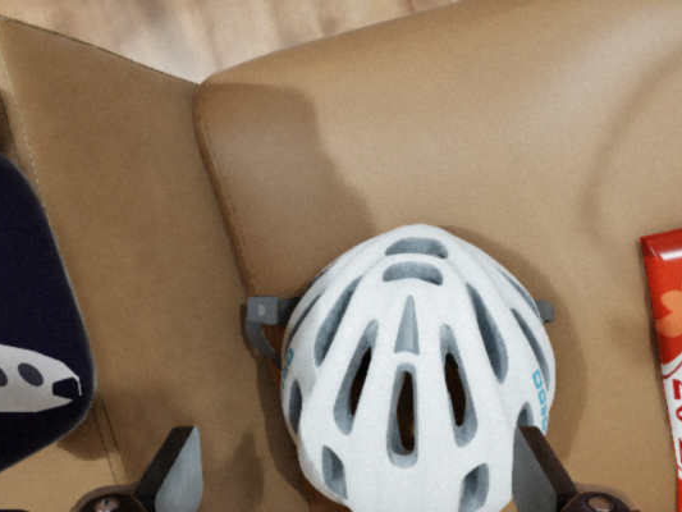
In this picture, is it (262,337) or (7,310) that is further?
(262,337)

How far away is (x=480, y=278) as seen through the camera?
0.410 m

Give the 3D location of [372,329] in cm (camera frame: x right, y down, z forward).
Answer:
(2.1, 4.9, 40.1)

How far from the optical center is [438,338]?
393mm

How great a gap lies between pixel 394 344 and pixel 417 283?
0.043m

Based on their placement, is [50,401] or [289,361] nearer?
[50,401]

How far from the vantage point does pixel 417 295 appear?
39.4 cm

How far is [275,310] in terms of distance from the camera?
0.504m

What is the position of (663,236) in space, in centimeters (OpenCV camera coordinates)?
(25.3, -1.5, 47.1)

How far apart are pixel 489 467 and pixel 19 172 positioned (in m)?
0.333

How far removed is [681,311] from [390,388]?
0.818ft

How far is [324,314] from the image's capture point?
1.396 feet

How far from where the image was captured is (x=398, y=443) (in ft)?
1.391

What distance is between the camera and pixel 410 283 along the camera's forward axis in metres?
0.398

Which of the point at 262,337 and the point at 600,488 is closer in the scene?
the point at 600,488

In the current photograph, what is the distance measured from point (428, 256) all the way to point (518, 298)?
0.239ft

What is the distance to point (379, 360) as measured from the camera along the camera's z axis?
1.301ft

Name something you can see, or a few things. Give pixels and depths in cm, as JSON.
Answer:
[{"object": "white helmet", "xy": [465, 309], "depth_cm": 39.3}]
